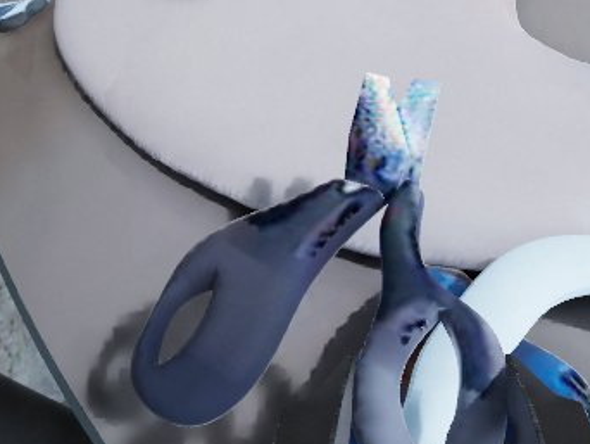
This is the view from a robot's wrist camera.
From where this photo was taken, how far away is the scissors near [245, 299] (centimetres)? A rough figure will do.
Estimated at 16 cm.

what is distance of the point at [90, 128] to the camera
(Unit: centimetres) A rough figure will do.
Roughly 40 cm from the viewpoint.

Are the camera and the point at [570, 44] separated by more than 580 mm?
no

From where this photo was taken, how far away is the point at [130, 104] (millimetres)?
377 mm, roughly.

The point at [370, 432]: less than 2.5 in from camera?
no

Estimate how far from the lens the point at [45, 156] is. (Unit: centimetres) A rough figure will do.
It's about 40 cm away.

